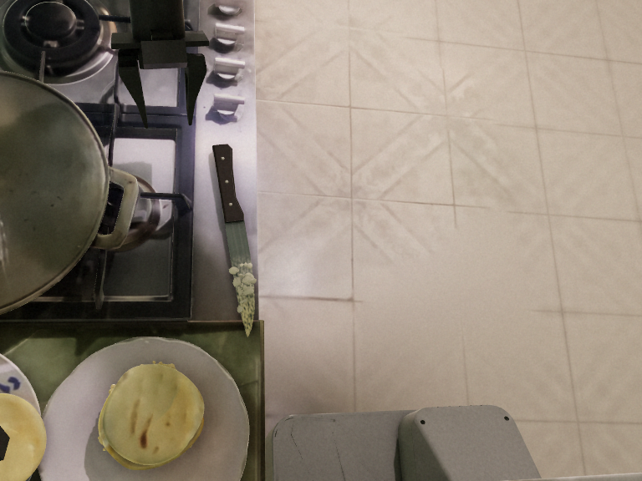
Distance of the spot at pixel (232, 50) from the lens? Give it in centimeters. 90.9
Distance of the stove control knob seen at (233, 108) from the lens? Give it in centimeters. 85.9
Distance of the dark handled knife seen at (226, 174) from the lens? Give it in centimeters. 81.8
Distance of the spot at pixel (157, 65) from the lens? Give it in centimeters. 62.7
